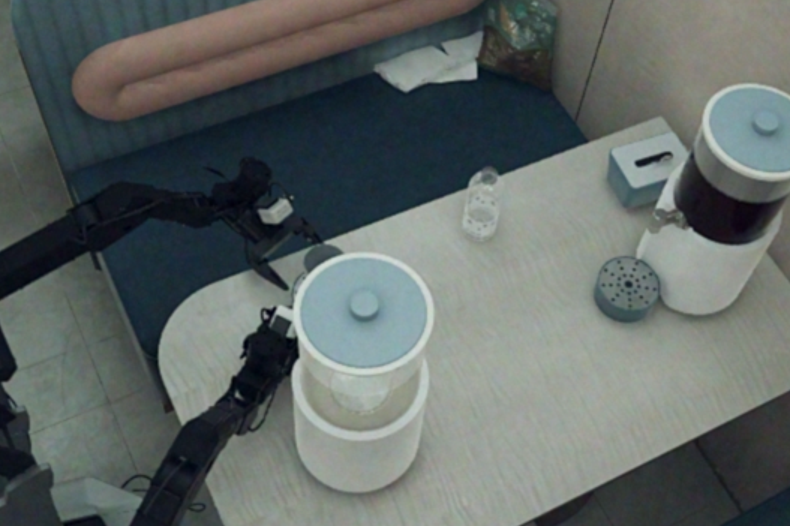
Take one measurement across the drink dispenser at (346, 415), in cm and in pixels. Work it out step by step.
True span: about 19.7 cm
Edge pixels: (293, 412), (422, 420)
Apparent span = sqrt((422 - 293)^2 + (420 - 412)^2) = 129 px
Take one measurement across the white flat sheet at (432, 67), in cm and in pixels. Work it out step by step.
True span: about 24.3 cm
Edge pixels: (388, 81), (477, 54)
Apparent span = sqrt((477 - 388)^2 + (81 - 54)^2) = 93 px
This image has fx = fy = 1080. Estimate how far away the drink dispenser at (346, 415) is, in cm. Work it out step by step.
Depth = focal length * true span / apparent span = 1080 * 19.7 / 129 = 164.9 cm
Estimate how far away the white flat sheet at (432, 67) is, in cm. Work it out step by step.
Depth = focal length * true span / apparent span = 1080 * 24.3 / 93 = 282.2 cm
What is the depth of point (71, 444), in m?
2.537
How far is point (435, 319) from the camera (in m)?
1.974
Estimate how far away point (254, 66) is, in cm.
240.0
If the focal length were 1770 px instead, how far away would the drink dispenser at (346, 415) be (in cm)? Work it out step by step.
Depth = focal length * true span / apparent span = 1770 * 19.7 / 129 = 270.3 cm
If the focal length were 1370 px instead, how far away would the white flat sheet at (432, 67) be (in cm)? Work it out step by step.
Depth = focal length * true span / apparent span = 1370 * 24.3 / 93 = 358.0 cm
